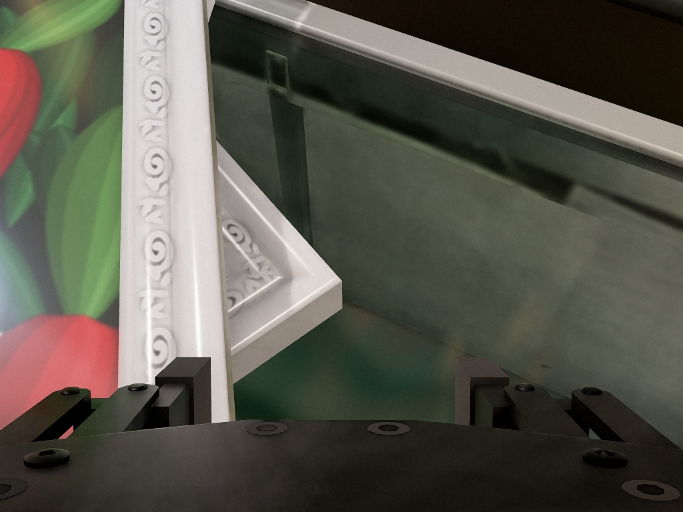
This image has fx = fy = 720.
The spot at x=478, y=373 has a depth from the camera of 13.0cm.
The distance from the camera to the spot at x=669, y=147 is 28.6cm.
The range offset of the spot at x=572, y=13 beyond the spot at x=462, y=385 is 177.3cm.
